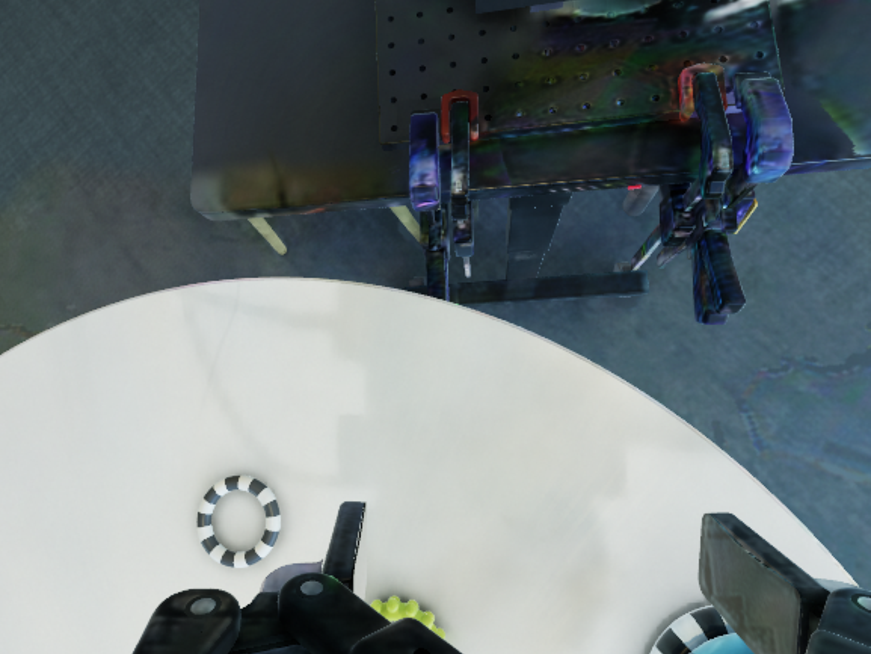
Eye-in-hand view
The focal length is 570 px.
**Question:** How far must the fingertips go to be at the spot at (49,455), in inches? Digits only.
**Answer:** 16.1

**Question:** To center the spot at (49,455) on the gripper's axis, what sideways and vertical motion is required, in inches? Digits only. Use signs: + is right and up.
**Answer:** (-12.1, -3.1)

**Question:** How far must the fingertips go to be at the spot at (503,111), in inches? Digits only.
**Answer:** 14.7

